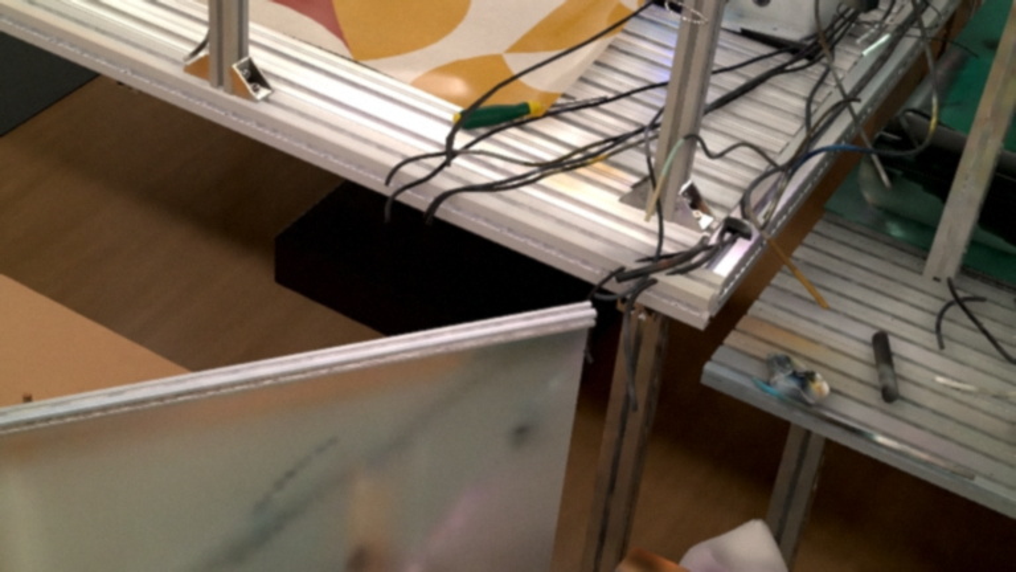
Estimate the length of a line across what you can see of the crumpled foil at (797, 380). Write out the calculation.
Actual size ≈ 6.2 cm
Edges: (766, 365), (826, 395)
Size in pixels = sqrt((826 - 766)^2 + (395 - 365)^2) = 67 px
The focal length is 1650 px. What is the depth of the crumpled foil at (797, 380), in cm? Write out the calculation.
Depth = focal length * actual size / size in pixels = 1650 * 6.2 / 67 = 152.7 cm
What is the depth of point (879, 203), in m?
1.700
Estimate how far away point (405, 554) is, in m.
1.687
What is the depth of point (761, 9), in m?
1.902
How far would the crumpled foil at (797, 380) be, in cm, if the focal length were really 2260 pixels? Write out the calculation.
Depth = focal length * actual size / size in pixels = 2260 * 6.2 / 67 = 209.1 cm
